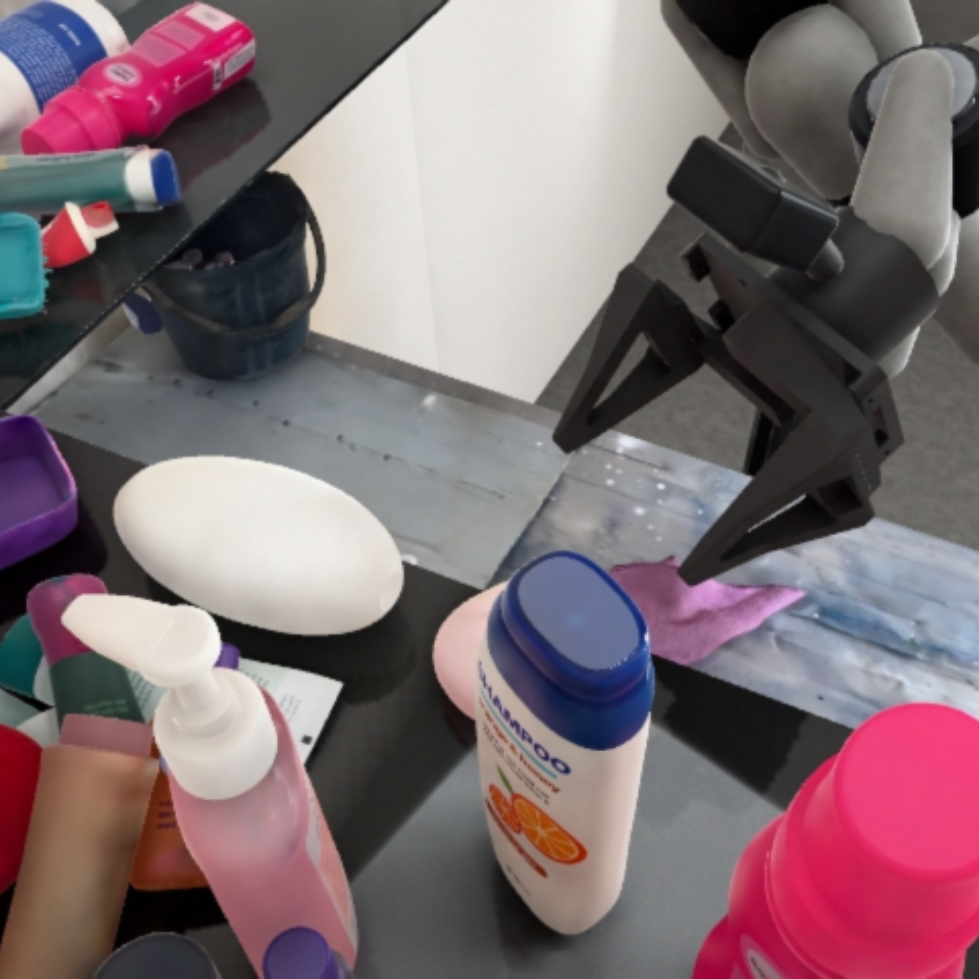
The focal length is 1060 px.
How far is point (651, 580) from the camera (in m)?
0.815
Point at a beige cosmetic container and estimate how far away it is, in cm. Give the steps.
Pixel: (100, 804)
Edges: (22, 856), (130, 880)
Span in the image = sqrt((130 - 22)**2 + (880 - 856)**2) = 111 px
True span ~ 3.6 cm
Depth = focal length * true span / span in the image = 1060 * 3.6 / 111 = 34.4 cm
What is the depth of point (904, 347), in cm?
87.6
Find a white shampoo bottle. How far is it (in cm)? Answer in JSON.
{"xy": [572, 816], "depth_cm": 31.4}
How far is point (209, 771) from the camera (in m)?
0.280
